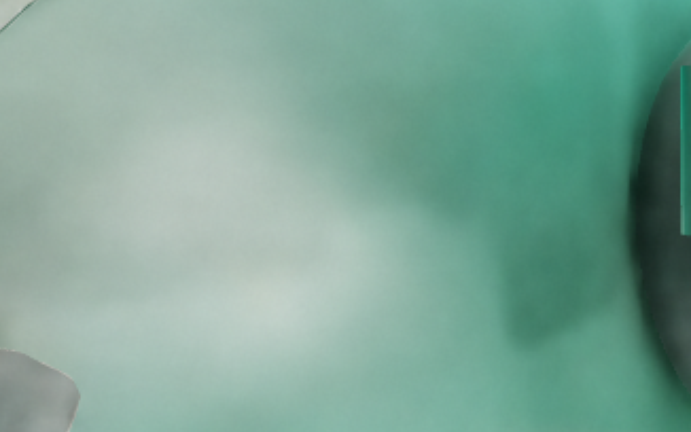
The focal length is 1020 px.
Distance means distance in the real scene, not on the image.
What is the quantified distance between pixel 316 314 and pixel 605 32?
107mm

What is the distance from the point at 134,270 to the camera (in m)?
0.173

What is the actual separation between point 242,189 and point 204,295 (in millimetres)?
21

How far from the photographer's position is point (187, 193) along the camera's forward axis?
0.180m

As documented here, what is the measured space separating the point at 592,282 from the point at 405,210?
0.055 m

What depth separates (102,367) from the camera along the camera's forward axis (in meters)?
0.168

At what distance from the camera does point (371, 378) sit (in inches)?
7.75

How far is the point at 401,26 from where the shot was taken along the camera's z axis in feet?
0.692

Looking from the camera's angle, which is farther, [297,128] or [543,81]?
[543,81]

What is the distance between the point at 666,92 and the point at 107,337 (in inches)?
5.86

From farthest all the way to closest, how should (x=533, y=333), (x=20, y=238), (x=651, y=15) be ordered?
(x=651, y=15) → (x=533, y=333) → (x=20, y=238)

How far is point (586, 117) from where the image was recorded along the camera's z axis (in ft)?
0.782

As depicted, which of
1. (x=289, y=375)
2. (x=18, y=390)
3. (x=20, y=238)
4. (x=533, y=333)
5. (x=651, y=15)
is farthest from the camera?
(x=651, y=15)

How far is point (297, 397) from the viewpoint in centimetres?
18.7

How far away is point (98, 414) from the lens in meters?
0.167

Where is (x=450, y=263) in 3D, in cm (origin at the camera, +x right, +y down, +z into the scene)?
(2.2, 1.0, 21.1)

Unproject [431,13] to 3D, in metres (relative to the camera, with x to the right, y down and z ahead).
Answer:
(0.018, -0.043, 0.216)

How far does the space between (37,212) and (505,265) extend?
3.97 inches

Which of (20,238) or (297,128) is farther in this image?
(297,128)

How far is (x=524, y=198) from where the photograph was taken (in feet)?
0.737

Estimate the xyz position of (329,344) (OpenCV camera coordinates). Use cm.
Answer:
(-0.3, 2.4, 19.2)

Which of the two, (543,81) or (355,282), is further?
(543,81)

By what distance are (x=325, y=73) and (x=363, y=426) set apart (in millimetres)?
69
